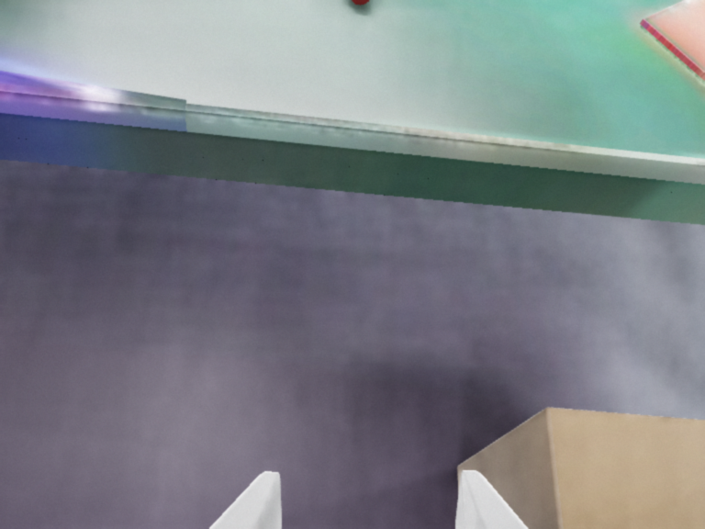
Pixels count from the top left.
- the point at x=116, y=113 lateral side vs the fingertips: Left.
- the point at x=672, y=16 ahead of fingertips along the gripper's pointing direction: 15.4 cm.
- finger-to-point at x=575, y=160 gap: 12.3 cm.
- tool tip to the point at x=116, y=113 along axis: 8.6 cm.
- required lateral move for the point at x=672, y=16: Right.
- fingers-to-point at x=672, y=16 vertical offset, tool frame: 7.1 cm up.
